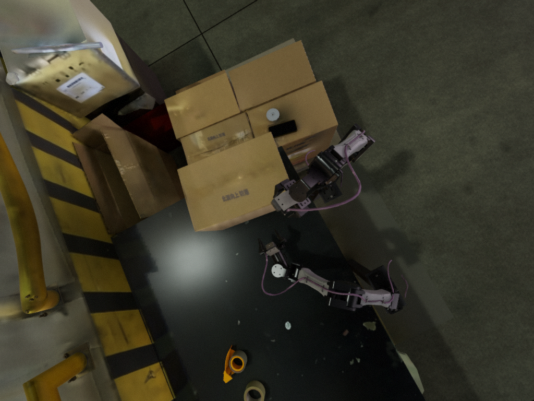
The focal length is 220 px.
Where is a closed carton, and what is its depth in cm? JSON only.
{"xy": [238, 199], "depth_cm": 93.0}
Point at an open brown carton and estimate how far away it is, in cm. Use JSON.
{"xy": [117, 178], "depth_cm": 166.7}
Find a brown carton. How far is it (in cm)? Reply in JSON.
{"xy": [272, 85], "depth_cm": 137.7}
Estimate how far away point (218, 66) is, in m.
2.200
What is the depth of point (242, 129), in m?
1.380
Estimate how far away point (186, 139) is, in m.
1.422
